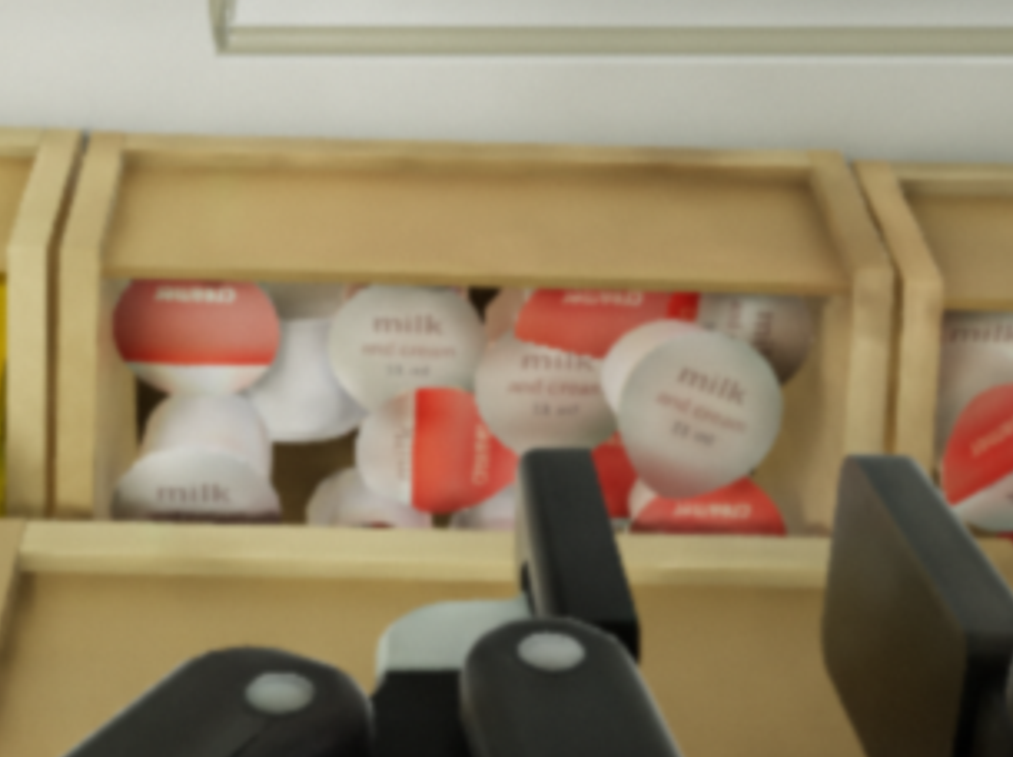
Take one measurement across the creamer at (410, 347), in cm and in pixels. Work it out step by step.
True size ≈ 3.3 cm
Endpoints: (329, 345), (484, 350)
Size in pixels = √((484 - 329)² + (350 - 345)²) = 155 px
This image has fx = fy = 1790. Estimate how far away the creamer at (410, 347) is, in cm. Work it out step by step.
Depth = focal length × true size / size in pixels = 1790 × 3.3 / 155 = 38.1 cm
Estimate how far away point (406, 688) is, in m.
0.127
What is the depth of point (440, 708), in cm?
12.5
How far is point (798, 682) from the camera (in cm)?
26.2
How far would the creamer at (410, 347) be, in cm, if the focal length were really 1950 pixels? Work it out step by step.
Depth = focal length × true size / size in pixels = 1950 × 3.3 / 155 = 41.5 cm
